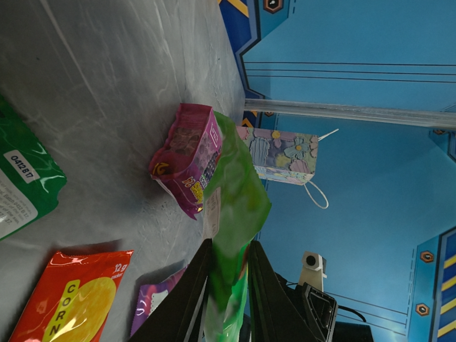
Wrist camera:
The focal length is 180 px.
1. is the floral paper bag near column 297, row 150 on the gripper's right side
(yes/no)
yes
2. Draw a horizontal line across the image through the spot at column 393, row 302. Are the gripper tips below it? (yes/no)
no
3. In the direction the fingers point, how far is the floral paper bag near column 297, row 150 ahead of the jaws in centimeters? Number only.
39.0
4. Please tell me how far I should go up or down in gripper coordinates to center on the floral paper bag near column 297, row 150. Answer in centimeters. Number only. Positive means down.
10.1
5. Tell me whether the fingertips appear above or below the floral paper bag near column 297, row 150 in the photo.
below
